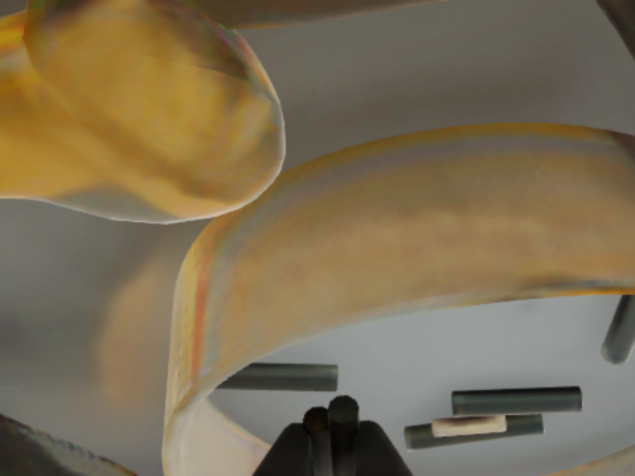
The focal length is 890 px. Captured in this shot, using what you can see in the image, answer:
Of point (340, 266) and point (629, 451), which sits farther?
point (629, 451)

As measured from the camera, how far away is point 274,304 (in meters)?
0.08

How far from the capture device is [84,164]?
6.3cm

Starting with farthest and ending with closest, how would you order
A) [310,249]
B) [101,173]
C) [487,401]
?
[487,401] → [310,249] → [101,173]

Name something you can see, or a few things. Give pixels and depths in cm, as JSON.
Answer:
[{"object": "beige tape roll", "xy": [230, 312], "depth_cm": 8.7}]

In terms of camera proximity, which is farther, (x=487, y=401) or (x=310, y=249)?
(x=487, y=401)

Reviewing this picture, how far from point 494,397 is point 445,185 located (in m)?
0.05

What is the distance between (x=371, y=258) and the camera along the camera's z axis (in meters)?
0.08

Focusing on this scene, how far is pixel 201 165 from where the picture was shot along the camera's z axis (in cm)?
6.3

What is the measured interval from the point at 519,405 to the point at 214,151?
0.245 feet

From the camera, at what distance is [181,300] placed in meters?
0.10

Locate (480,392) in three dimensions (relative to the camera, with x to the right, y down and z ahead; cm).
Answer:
(2.3, 2.1, 12.2)

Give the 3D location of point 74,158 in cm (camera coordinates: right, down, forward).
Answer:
(-1.7, -0.6, 6.2)

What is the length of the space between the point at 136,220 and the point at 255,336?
0.061ft

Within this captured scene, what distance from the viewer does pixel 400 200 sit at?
83 millimetres

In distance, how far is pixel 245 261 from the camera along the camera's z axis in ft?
0.29

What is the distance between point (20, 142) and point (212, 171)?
1.3cm

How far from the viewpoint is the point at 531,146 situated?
0.08m
